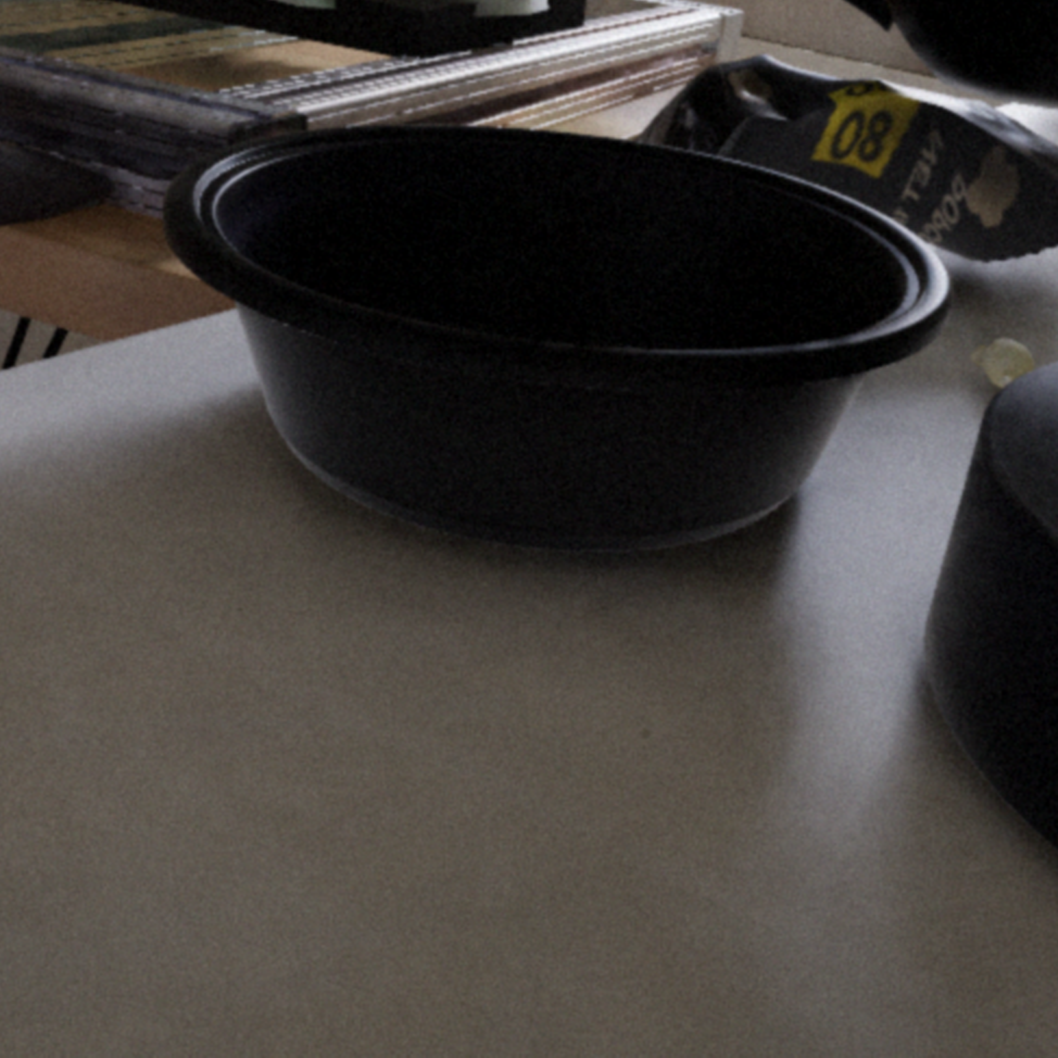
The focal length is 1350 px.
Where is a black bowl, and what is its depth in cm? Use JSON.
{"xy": [524, 311], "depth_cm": 39.9}
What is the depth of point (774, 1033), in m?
0.176
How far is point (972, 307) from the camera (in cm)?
47.6
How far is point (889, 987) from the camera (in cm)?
18.6
